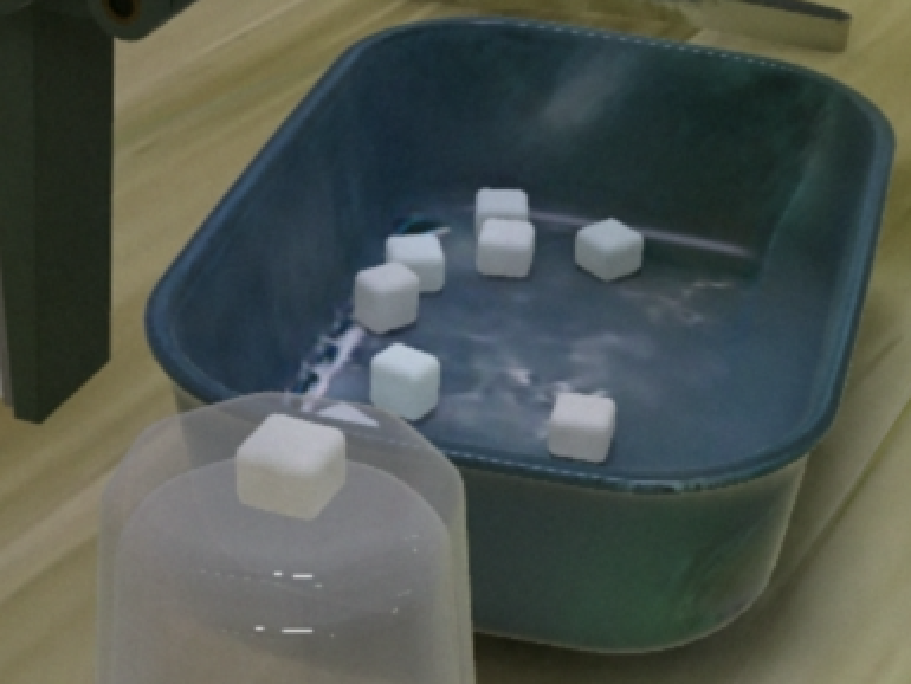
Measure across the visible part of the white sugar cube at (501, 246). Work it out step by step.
Actual size: about 1.7 cm
Endpoints: (477, 244), (534, 250)
Size in the image = sqrt((534 - 477)^2 + (250 - 244)^2) = 57 px
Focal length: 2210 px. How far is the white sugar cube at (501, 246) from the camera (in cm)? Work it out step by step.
Distance from the camera = focal length * actual size / size in the image = 2210 * 1.7 / 57 = 65.9 cm
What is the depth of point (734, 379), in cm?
63.3
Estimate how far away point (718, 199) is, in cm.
69.5
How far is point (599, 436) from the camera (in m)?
0.584
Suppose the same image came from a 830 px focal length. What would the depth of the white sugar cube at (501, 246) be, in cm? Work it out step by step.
Distance from the camera = focal length * actual size / size in the image = 830 * 1.7 / 57 = 24.8 cm
